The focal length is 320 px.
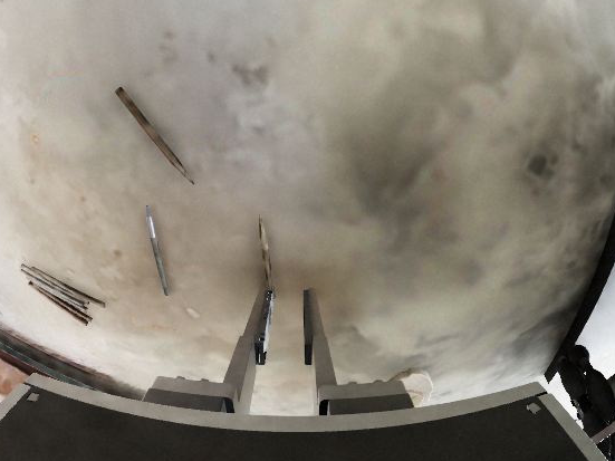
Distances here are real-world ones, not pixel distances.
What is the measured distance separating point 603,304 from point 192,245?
0.404 m

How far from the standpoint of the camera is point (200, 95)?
0.445ft

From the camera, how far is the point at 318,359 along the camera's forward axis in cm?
11.0

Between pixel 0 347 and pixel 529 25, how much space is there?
0.567 m

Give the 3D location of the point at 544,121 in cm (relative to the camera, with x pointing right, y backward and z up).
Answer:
(14.1, -14.5, 6.4)

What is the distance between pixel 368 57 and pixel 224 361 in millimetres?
263

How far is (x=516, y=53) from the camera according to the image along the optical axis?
0.406 ft

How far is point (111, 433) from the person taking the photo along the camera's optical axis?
0.056 metres

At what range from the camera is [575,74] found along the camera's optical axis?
4.97 inches

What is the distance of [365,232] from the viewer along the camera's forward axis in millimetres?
187

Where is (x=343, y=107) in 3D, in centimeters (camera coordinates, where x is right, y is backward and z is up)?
(1.7, -14.3, 5.8)

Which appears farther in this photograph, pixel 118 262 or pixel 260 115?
pixel 118 262

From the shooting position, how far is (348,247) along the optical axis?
19.3 centimetres

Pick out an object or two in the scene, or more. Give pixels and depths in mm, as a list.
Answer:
- pointed dark brown rod [161,143]: 144 mm
- beige irregular slab [419,384]: 298 mm
- blunt metal rod [68,287]: 206 mm
- slender dark grey rod [165,288]: 203 mm

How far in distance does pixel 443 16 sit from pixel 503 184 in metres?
0.107

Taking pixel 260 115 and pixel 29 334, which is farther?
pixel 29 334

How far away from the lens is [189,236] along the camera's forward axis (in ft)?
0.603
